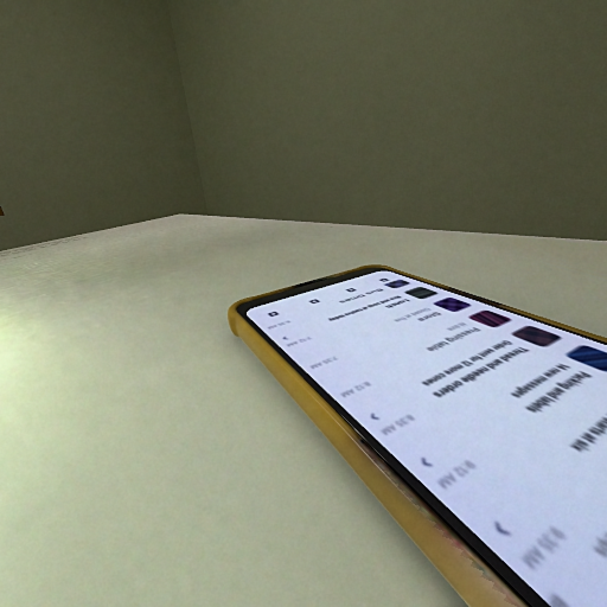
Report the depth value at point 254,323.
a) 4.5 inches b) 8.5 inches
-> a
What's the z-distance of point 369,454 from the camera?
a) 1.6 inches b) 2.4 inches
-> b
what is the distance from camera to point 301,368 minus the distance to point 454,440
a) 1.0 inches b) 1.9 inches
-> a
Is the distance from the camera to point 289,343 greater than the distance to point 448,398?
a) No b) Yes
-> b
